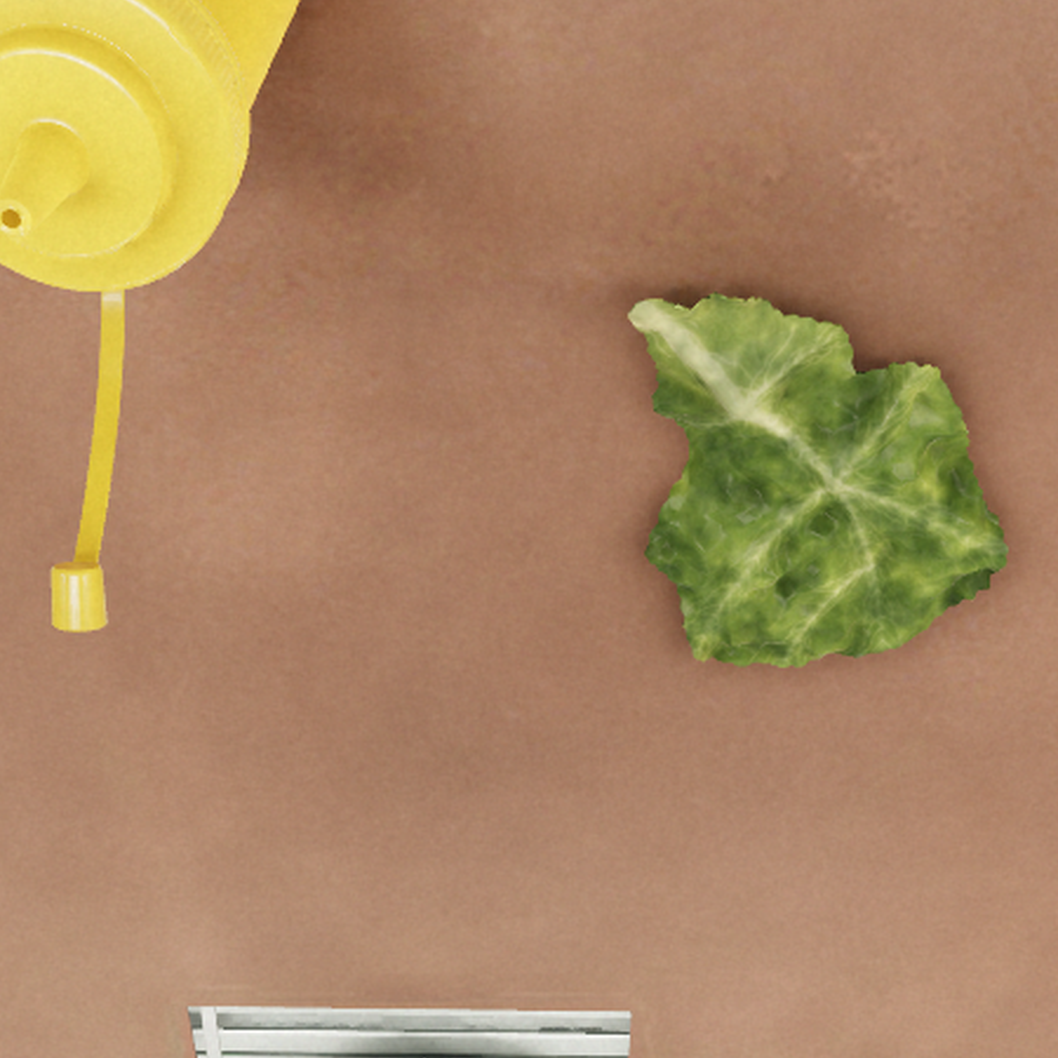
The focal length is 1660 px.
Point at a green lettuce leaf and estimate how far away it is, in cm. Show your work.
Pixel: (833, 509)
Edges: (672, 485), (973, 464)
Apparent size = sqrt((973 - 672)^2 + (485 - 464)^2) = 302 px
Physical size ≈ 10.2 cm
Depth = focal length * physical size / apparent size = 1660 * 10.2 / 302 = 56.1 cm
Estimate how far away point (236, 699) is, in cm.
62.4
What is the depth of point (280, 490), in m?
0.570
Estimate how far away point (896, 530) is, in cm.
57.0
